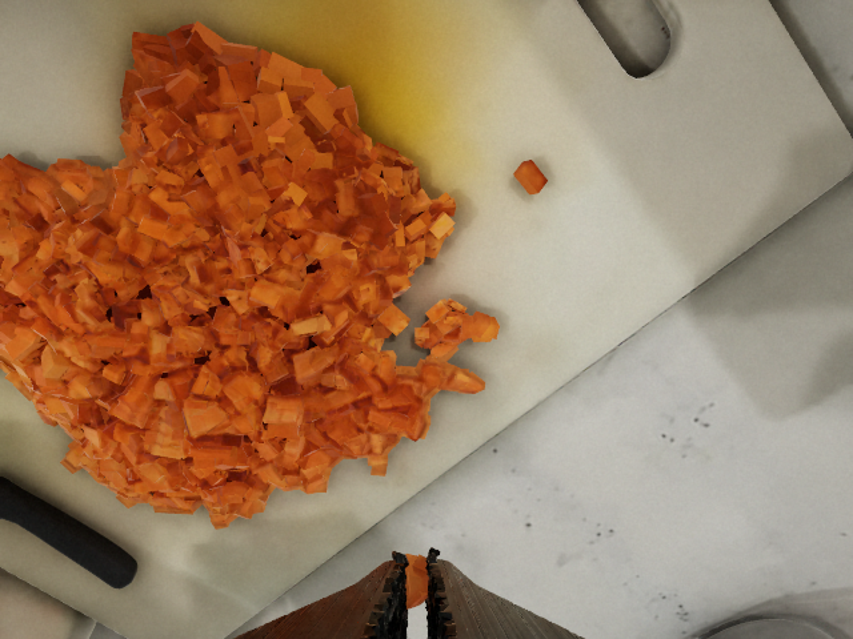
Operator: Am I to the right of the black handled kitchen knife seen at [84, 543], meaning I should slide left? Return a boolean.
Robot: true
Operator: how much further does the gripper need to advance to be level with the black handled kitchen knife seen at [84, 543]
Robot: 14 cm along the approach axis.
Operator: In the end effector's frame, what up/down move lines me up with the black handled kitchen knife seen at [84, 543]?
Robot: It's 7 cm down.
